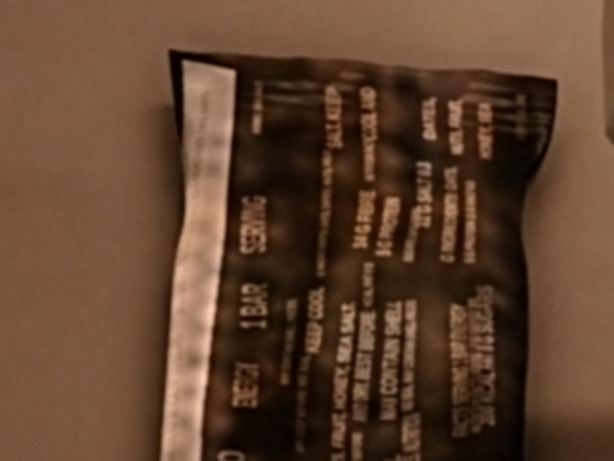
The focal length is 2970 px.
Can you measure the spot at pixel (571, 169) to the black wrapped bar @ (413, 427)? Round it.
0.07 metres
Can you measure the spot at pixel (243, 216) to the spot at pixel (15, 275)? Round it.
0.04 metres
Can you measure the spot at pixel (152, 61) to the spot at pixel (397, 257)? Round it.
0.07 metres
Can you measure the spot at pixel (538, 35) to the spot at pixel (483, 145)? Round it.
0.04 metres
